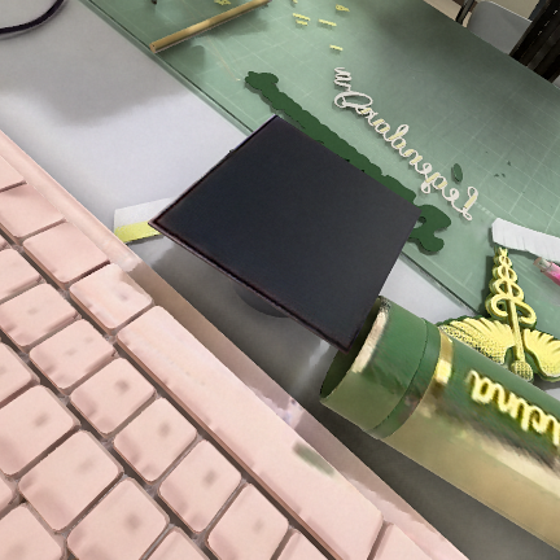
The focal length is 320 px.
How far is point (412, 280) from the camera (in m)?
0.170
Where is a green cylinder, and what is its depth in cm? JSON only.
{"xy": [447, 384], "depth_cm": 9.8}
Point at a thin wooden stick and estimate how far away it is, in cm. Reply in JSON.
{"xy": [161, 44], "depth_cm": 20.2}
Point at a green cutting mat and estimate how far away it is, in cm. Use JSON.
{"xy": [532, 176], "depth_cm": 23.7}
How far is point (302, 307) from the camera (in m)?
0.106
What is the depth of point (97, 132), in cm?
16.8
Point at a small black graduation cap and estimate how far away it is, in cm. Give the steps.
Location: (324, 227)
Edge pixels: (205, 172), (382, 288)
Span in the image = sqrt((382 - 205)^2 + (288 - 172)^2) = 212 px
Physical span ≈ 7.9 cm
Distance = focal length * physical span / span in the image = 320 * 7.9 / 212 = 11.9 cm
